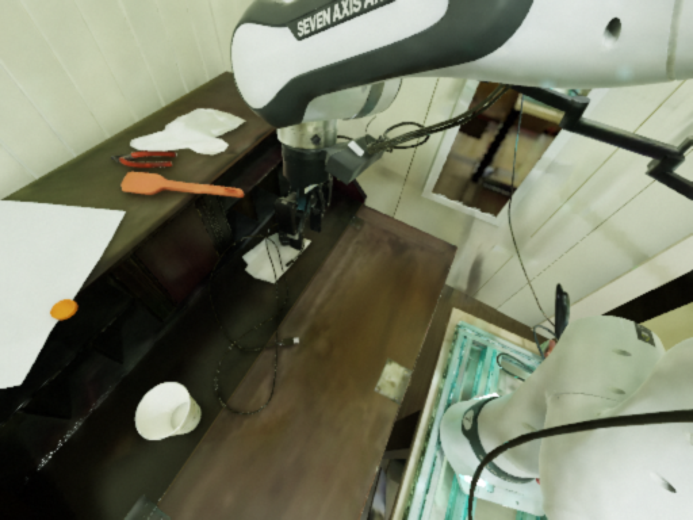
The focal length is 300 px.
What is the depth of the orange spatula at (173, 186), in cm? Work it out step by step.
Real span ≈ 23.3 cm
Opposite edges: (123, 181), (243, 194)
Apparent span = sqrt((243 - 123)^2 + (194 - 181)^2) = 121 px
Distance = focal length * real span / apparent span = 300 * 23.3 / 121 = 57.8 cm
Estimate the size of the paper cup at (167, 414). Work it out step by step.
Real span ≈ 9.2 cm
Opposite edges: (160, 384), (172, 435)
Apparent span = sqrt((172 - 160)^2 + (435 - 384)^2) = 52 px
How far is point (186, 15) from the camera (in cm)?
73.3
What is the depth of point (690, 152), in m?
0.83
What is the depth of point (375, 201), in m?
1.59
